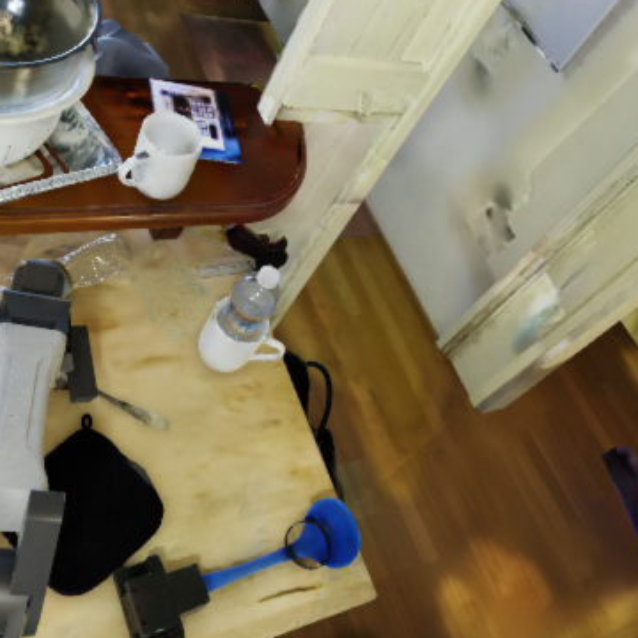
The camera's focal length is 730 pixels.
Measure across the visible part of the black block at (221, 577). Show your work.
Physical size ≈ 21.3 cm
Endpoints: (126, 618), (285, 550)
Size in pixels = √((285 - 126)² + (618 - 550)²) = 173 px
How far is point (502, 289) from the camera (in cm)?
228.1
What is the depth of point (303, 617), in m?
0.898
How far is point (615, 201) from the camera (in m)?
1.939
